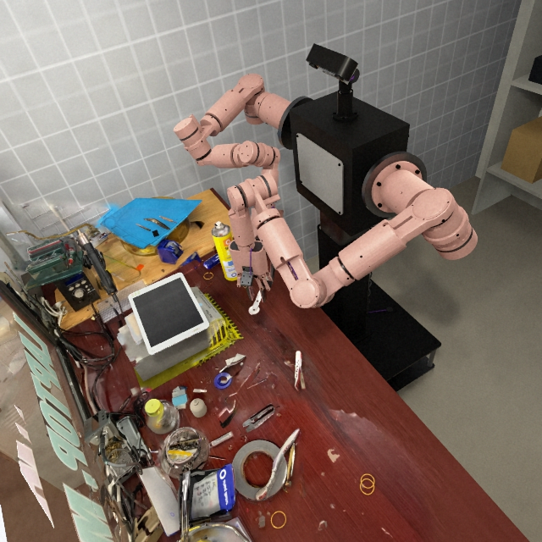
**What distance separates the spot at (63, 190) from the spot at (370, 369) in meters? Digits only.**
1.29

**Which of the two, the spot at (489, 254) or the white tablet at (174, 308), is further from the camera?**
spot at (489, 254)

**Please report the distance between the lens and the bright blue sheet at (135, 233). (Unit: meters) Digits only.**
1.57

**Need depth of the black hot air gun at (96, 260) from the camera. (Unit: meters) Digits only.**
1.38

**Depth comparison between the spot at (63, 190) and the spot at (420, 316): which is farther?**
spot at (420, 316)

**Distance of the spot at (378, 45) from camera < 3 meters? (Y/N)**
Y

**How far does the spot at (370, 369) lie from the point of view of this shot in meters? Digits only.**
1.15

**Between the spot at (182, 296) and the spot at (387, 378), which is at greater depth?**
spot at (387, 378)

